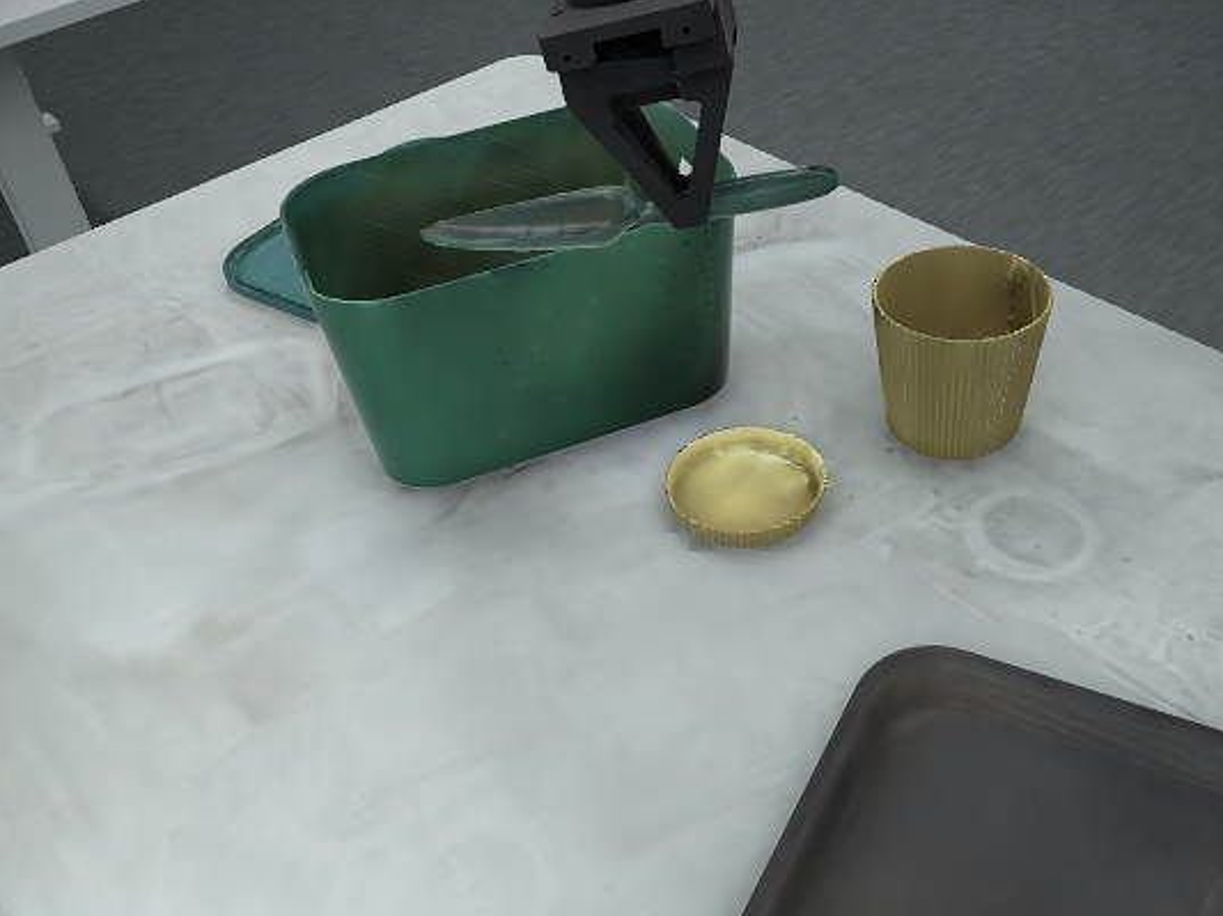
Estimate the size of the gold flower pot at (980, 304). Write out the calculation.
Actual span ≈ 12.5 cm
Edge pixels: (962, 245), (962, 460)
Span in pixels = 460 - 245 = 215 px
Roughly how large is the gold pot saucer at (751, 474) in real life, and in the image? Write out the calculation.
Actual span ≈ 9.3 cm
Edge pixels: (663, 486), (826, 486)
Span in pixels = 826 - 663 = 163 px
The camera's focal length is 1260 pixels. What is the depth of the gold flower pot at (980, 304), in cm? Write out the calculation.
Depth = focal length · actual span / span in pixels = 1260 · 12.5 / 215 = 73.3 cm
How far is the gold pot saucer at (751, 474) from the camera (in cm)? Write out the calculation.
Depth = focal length · actual span / span in pixels = 1260 · 9.3 / 163 = 71.9 cm
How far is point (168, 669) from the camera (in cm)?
66.7
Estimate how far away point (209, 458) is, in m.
0.801
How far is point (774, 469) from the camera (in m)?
0.733
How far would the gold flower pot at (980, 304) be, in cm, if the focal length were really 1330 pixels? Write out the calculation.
Depth = focal length · actual span / span in pixels = 1330 · 12.5 / 215 = 77.3 cm
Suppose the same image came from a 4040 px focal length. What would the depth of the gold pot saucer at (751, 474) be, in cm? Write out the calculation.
Depth = focal length · actual span / span in pixels = 4040 · 9.3 / 163 = 230.5 cm
